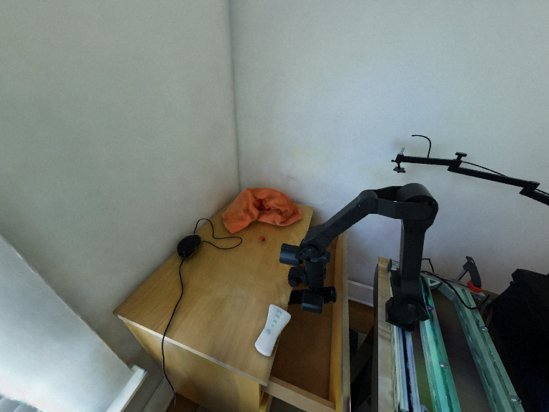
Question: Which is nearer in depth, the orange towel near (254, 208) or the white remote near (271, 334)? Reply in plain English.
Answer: Looks like the white remote.

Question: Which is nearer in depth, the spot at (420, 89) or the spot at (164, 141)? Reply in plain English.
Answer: Looks like the spot at (164, 141).

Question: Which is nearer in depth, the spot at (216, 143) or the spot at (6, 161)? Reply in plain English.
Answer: Looks like the spot at (6, 161).

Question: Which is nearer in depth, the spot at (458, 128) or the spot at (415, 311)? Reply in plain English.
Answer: Looks like the spot at (415, 311).

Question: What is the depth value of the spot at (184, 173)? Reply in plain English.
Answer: It's roughly 72.9 cm from the lens.

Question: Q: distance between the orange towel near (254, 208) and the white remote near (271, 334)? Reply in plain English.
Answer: 52.4 cm or so.

